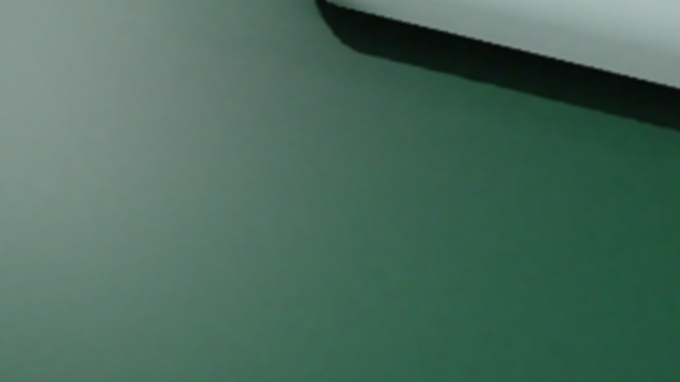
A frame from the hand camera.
The depth at pixel column 93, row 14 is 45 centimetres.
In camera coordinates, pixel column 62, row 239 has a depth of 42 centimetres.
The distance from the camera to pixel column 502, row 327 is 42 centimetres.
The range from the camera to pixel column 126, row 213 is 43 centimetres.
In camera coordinates, pixel column 243, row 45 has a depth of 44 centimetres.
